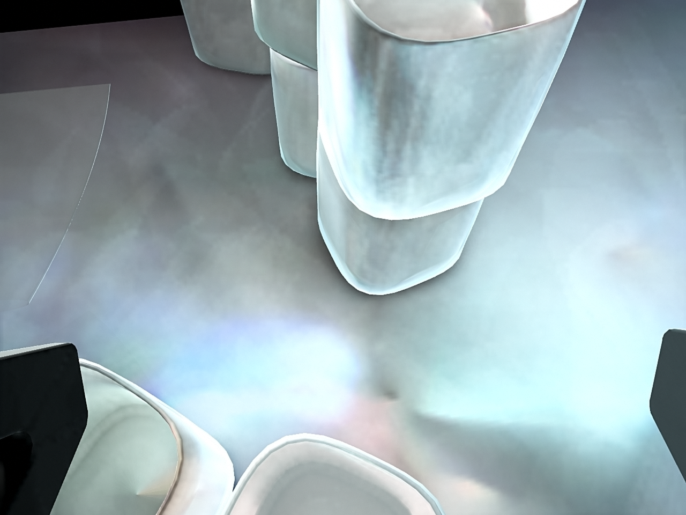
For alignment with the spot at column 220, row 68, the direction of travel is left.
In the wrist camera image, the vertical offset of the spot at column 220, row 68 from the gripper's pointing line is 5 cm up.
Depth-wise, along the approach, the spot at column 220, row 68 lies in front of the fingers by 32 cm.
